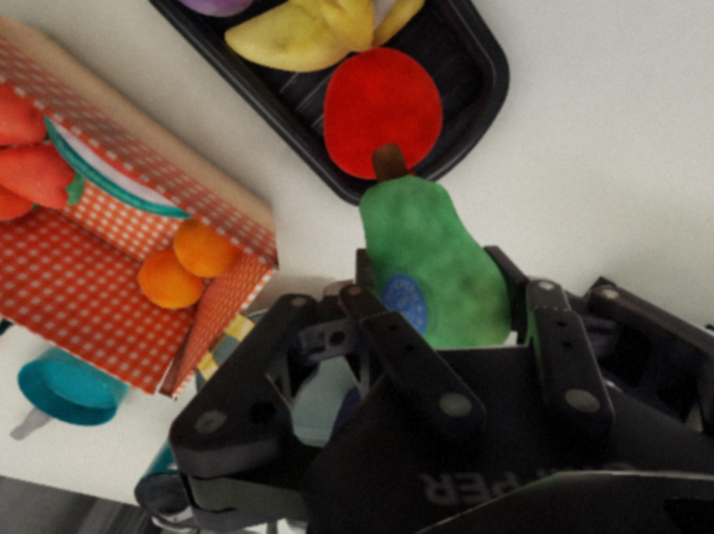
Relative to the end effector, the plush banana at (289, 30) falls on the left.
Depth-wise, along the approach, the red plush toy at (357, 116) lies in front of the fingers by 7.1 centimetres.
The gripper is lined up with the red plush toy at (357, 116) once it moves 3.1 centimetres to the left and 6.1 centimetres up.
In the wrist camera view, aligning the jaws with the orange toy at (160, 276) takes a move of 20.3 centimetres to the left and 7.2 centimetres down.
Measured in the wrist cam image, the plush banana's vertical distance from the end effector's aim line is 10.9 centimetres up.
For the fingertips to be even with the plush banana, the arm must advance 10.5 centimetres.
